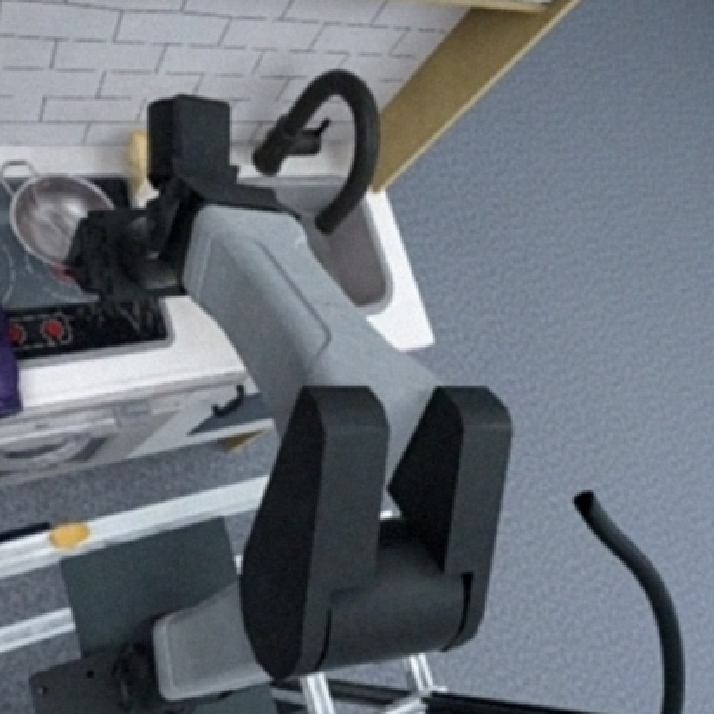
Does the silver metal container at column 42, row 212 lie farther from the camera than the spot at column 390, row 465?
yes
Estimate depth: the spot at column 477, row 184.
204.2 cm
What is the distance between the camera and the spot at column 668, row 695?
47.7 cm
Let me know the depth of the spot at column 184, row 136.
47.5 cm
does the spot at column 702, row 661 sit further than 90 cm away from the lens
yes
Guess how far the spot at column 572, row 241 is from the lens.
217.1 cm
